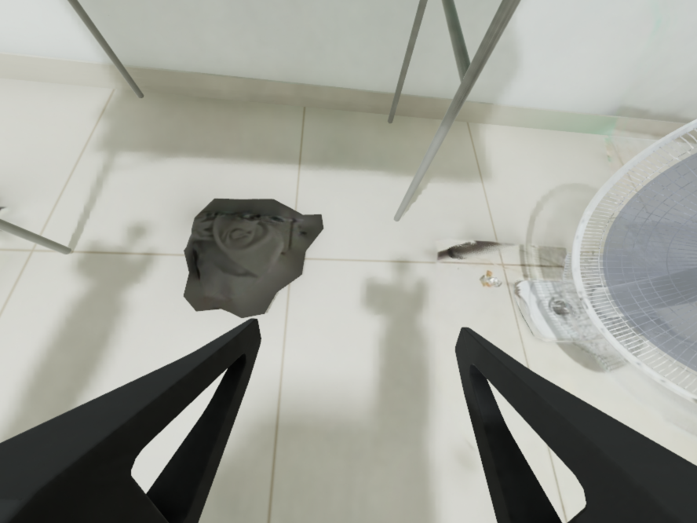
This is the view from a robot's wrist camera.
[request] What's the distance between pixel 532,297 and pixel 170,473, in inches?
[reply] 31.0 inches.
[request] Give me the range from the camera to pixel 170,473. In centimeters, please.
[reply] 8.2 centimeters.
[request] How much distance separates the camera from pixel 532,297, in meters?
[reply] 0.649 meters.
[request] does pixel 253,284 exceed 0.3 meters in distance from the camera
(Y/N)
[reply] Y.
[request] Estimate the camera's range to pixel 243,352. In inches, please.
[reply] 4.0 inches.
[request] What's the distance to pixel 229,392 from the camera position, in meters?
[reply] 0.096 meters.
